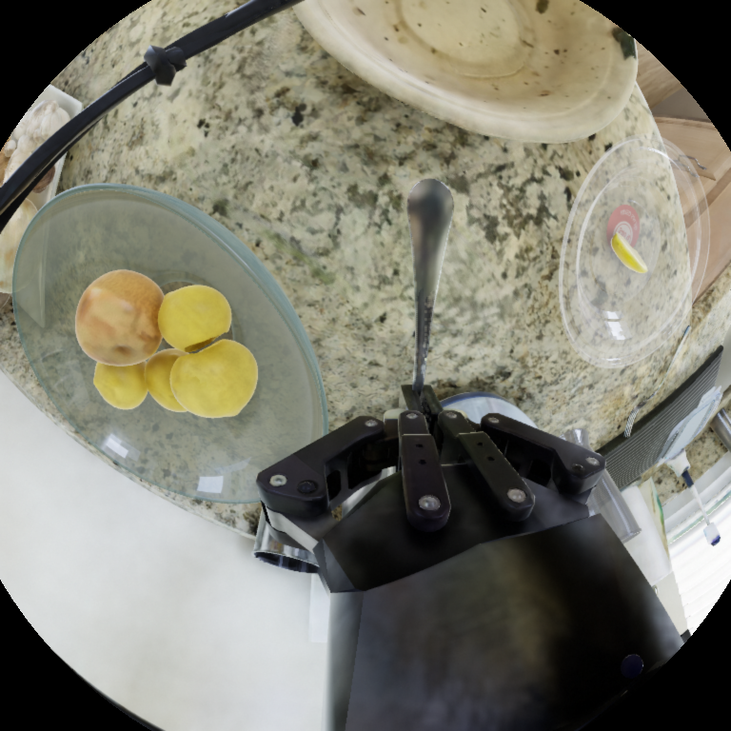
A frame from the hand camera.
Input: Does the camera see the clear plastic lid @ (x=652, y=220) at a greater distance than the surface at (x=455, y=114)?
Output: yes
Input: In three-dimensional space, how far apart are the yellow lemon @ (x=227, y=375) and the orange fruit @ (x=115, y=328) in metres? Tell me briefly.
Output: Around 0.094 m.
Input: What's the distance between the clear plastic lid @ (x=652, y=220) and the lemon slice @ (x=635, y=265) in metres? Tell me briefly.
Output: 0.065 m or so.
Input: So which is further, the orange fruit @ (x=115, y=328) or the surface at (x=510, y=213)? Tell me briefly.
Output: The farther one is the surface at (x=510, y=213).
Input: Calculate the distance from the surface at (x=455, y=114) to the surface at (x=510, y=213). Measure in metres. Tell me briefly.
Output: My estimate is 0.111 m.
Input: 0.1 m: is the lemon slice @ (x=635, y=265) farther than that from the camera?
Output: yes
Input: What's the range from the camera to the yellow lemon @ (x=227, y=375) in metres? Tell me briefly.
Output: The depth is 0.199 m.
